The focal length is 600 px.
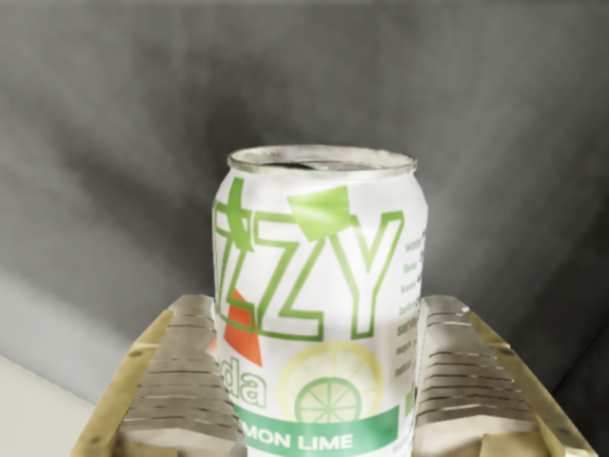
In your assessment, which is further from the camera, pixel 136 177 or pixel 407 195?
pixel 136 177

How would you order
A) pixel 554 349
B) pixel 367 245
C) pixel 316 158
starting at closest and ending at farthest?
pixel 367 245 → pixel 316 158 → pixel 554 349

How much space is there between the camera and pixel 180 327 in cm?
16.1

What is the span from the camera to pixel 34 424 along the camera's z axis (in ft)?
0.751

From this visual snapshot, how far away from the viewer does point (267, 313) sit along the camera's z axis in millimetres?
159

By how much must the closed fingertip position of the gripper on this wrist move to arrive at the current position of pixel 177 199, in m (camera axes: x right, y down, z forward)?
(-0.055, -0.041, 0.041)

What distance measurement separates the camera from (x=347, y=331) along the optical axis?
0.158m

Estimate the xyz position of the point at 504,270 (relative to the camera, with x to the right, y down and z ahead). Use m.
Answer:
(0.085, 0.018, 0.259)

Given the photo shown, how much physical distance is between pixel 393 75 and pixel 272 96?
4.9 centimetres

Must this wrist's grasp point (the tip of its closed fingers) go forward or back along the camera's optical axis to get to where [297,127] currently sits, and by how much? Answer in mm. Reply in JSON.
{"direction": "forward", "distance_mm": 39}

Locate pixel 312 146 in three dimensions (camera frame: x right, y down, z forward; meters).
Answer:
(0.003, -0.027, 0.201)

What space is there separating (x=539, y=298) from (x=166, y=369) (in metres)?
0.182

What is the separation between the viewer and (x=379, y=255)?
15.5cm

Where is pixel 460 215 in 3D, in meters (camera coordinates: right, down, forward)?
(0.065, -0.005, 0.253)

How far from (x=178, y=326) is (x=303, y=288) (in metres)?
0.036

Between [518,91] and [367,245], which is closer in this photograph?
[367,245]

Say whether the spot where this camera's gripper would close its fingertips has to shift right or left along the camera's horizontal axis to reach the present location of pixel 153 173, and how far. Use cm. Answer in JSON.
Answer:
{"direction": "left", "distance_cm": 6.4}

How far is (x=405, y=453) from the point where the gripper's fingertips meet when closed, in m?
0.052

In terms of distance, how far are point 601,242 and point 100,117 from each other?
214mm

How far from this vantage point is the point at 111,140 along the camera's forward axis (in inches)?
9.37

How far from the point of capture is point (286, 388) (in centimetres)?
16.1

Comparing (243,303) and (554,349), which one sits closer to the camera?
(243,303)

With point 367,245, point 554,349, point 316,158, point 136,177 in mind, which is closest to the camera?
point 367,245

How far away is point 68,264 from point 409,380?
149 millimetres

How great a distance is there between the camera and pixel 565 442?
0.373ft

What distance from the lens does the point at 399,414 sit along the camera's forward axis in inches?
6.84

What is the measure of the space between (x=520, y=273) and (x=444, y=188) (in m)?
0.051
